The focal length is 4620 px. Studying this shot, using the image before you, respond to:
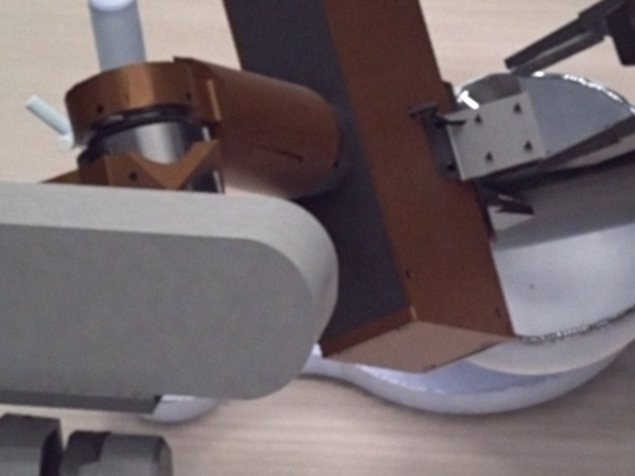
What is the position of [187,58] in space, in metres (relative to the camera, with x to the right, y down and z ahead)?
(-0.047, -0.065, 1.675)

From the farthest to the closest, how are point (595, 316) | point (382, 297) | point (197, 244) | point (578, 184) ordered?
point (595, 316) → point (578, 184) → point (382, 297) → point (197, 244)

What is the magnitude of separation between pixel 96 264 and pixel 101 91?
18.84 inches

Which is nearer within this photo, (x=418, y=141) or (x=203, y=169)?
(x=203, y=169)

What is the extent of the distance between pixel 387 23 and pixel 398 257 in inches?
4.47

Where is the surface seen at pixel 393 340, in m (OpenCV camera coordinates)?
(0.029, 0.039, 1.752)

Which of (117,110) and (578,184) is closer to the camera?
(117,110)

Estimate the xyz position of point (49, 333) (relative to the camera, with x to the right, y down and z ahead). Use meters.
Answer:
(-0.067, 0.024, 1.159)

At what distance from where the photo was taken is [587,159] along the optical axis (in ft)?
6.15

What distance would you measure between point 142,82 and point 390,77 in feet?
0.61

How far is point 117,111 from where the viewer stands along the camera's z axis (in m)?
1.62

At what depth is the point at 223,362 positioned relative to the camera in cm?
115.4

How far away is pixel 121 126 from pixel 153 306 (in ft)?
1.57

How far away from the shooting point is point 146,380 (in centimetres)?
115.9

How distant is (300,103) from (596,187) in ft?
0.74

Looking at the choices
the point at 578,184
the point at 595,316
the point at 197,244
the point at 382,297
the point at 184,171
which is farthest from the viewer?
the point at 595,316

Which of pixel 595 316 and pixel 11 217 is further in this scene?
pixel 595 316

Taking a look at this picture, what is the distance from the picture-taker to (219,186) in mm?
1634

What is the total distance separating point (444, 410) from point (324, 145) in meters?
0.33

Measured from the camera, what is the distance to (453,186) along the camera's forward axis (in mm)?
1803

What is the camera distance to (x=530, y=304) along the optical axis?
2.04 m

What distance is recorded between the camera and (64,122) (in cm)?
194.5

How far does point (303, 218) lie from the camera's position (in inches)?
46.38
